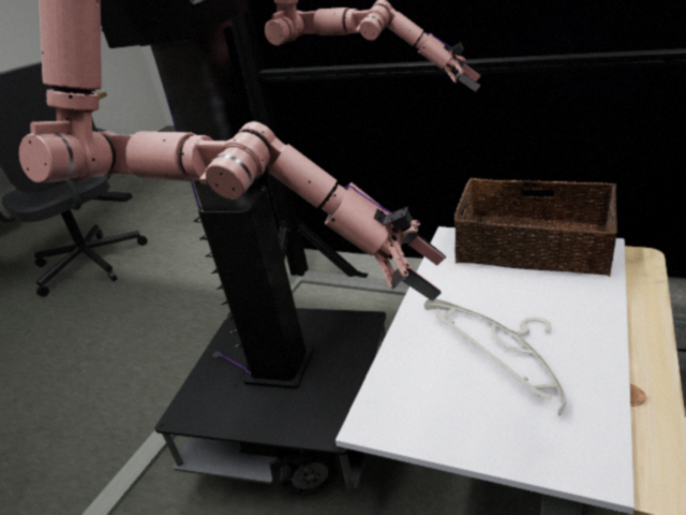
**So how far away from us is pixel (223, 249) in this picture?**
Approx. 1.38 meters.

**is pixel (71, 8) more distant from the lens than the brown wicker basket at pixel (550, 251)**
No.

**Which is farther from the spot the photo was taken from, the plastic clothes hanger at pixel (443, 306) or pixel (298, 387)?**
Pixel (298, 387).

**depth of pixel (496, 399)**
Approx. 1.05 meters.

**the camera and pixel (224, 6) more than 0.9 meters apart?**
Yes.

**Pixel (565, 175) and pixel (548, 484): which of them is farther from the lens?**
Pixel (565, 175).

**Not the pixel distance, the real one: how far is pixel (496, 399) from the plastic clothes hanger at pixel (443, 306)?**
Approx. 0.29 meters.

